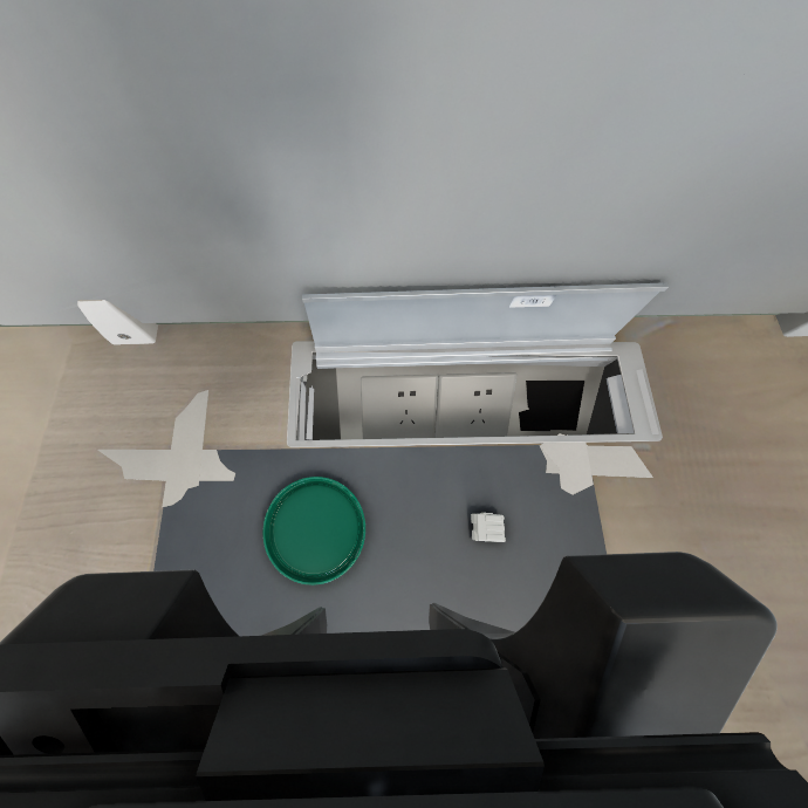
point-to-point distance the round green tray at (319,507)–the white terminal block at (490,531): 15.2 centimeters
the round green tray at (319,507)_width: 9.2 centimeters
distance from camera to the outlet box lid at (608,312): 30.8 centimeters
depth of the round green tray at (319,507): 30.6 centimeters
